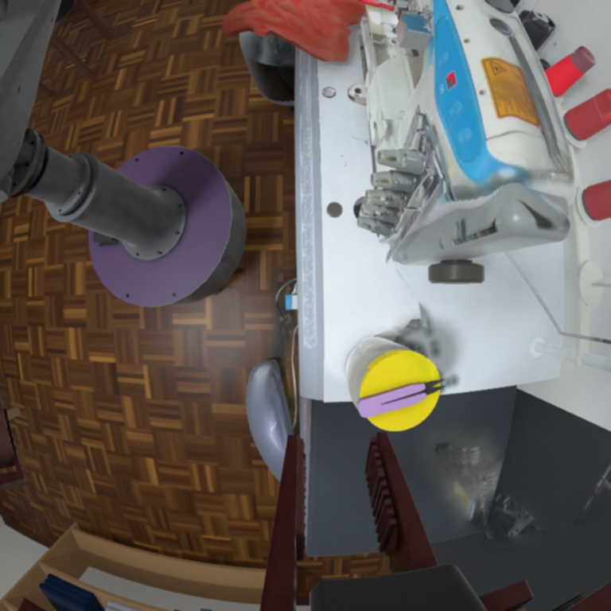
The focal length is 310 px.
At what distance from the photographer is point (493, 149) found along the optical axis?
18.2 centimetres

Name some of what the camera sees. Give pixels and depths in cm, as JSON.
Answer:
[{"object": "purple thread snips", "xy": [386, 403], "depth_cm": 36.1}, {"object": "yellow jar lid", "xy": [408, 369], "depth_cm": 36.7}, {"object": "red thread cone", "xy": [597, 119], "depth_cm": 26.1}, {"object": "yellow lidded container", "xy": [356, 363], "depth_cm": 40.8}]

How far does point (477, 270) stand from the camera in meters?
0.335

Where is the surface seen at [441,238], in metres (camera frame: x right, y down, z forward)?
(0.142, -0.070, 0.299)

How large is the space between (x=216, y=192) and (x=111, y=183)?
1.297 feet

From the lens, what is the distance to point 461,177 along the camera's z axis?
0.219 metres

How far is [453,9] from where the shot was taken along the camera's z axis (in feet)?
0.574

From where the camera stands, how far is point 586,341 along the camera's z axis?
362mm

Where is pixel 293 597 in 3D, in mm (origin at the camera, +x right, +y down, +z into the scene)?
(-3, 71, 53)

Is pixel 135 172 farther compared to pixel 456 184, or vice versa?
pixel 135 172

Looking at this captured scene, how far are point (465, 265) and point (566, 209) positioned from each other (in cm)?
16.0

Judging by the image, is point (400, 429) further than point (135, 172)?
No

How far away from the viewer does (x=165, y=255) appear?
3.036 ft

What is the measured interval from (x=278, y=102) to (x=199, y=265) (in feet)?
2.668

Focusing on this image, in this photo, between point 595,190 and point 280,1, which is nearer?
point 595,190

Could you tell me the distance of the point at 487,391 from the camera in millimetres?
605

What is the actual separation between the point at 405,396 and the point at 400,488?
0.983ft

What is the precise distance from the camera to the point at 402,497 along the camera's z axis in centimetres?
8.3
